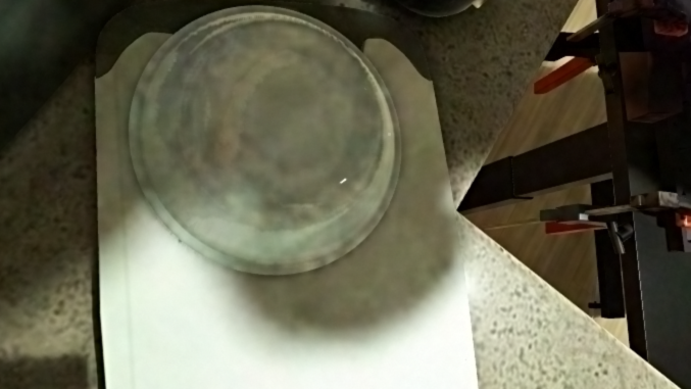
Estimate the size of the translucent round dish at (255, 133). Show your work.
Real span ~ 17.6 cm
Opposite edges: (128, 139), (400, 139)
Apparent span = 400 - 128 = 272 px
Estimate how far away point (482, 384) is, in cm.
31.1
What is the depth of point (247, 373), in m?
0.264
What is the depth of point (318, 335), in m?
0.277
